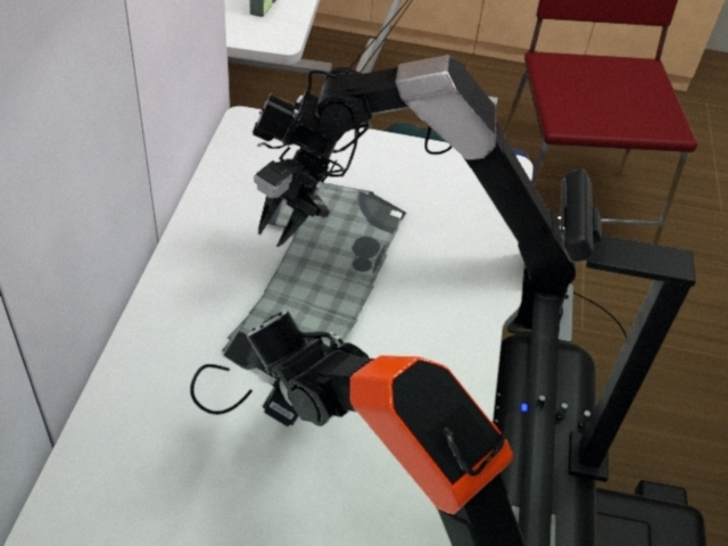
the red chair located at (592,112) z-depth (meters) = 2.3
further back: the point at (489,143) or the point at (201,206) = point at (201,206)
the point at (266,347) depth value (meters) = 1.0
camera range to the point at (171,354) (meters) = 1.3
